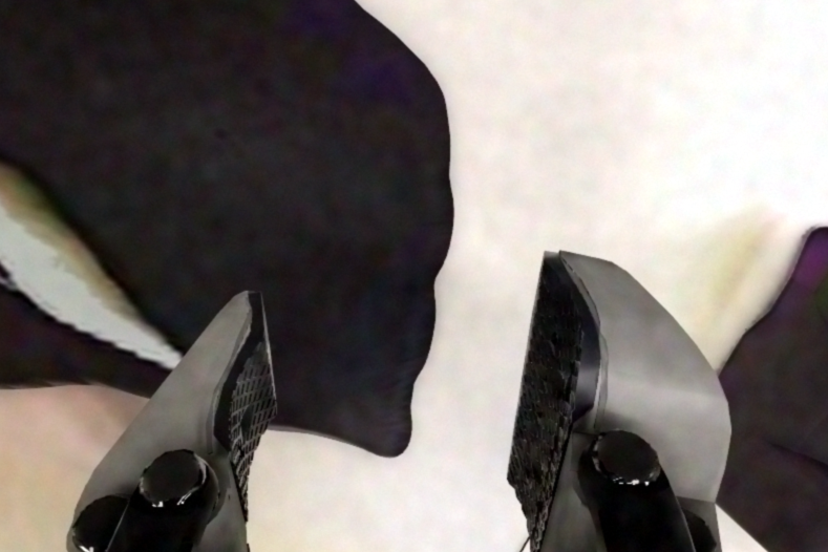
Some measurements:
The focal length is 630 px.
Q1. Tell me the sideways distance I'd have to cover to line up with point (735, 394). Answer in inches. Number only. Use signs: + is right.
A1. 5.3

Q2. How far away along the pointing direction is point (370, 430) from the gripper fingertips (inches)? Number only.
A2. 2.6

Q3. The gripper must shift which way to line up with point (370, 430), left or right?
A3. left

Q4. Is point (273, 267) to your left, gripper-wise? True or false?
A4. true

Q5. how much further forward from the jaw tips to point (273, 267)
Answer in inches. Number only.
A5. 3.4

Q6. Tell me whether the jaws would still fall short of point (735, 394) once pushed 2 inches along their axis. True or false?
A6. true

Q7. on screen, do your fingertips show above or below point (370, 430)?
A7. above

